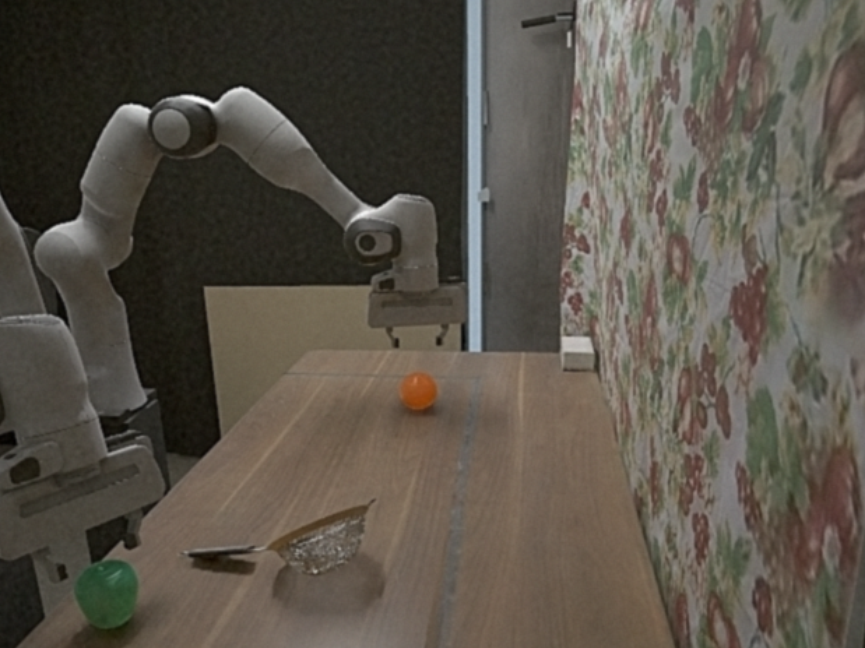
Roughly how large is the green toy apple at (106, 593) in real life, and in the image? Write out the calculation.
Real size ~ 7.8 cm
Edge pixels: (106, 560), (106, 628)
Apparent size = 628 - 560 = 68 px
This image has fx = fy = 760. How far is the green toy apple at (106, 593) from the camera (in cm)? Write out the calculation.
Depth = focal length * real size / apparent size = 760 * 7.8 / 68 = 87.2 cm
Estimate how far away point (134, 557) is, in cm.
105.3
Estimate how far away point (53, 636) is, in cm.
89.2
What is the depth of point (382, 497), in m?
1.199
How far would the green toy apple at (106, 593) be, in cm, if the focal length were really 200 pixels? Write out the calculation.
Depth = focal length * real size / apparent size = 200 * 7.8 / 68 = 22.9 cm
